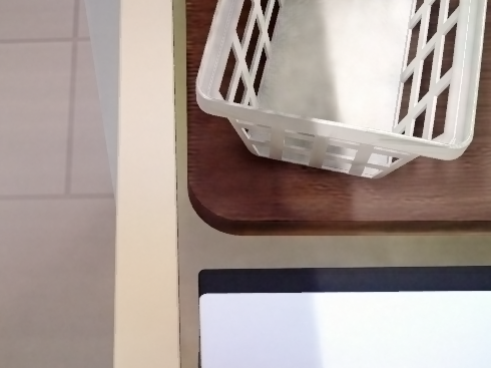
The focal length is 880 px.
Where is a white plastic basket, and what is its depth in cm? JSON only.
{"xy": [339, 57], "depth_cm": 40.7}
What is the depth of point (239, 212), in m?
0.372
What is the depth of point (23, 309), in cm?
127.7
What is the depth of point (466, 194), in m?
0.369
